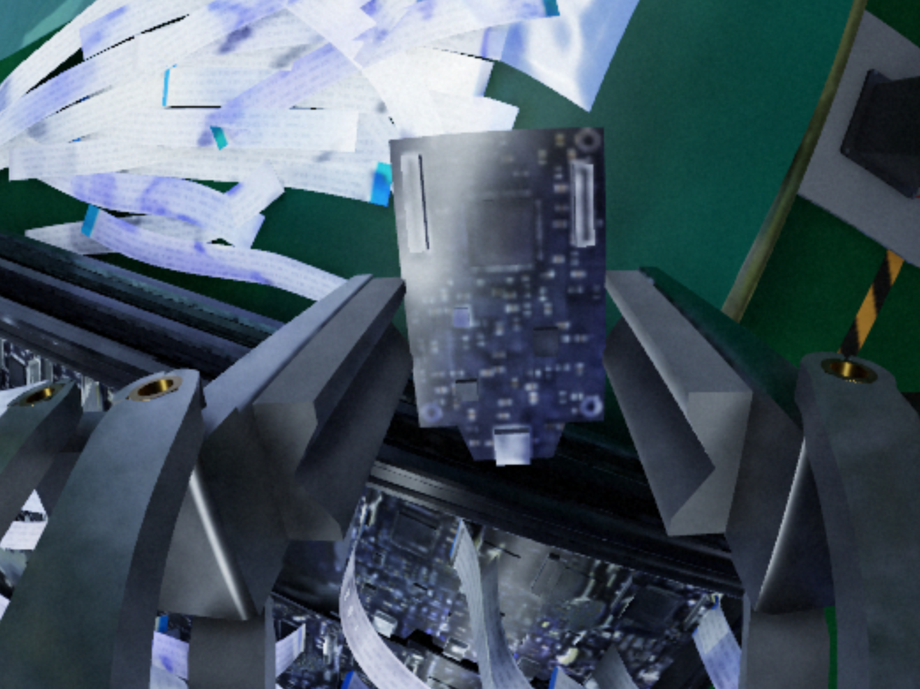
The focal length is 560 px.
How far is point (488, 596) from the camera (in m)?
0.164
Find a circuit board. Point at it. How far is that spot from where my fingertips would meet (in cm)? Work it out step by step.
Where the fingertips would meet: pixel (506, 314), depth ≈ 11.8 cm
Circuit board: pixel (528, 258), depth ≈ 10.6 cm
Ahead = object depth − fingertip depth = 10.6 − 11.8 = -1.2 cm
Right of the fingertips ≈ 0.4 cm
Down from the fingertips ≈ -0.9 cm
Distance = √(ahead² + right² + down²) = √((-1.2)² + 0.4² + (-0.9)²) = 1.6 cm
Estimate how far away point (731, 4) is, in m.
0.162
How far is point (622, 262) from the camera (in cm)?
21.3
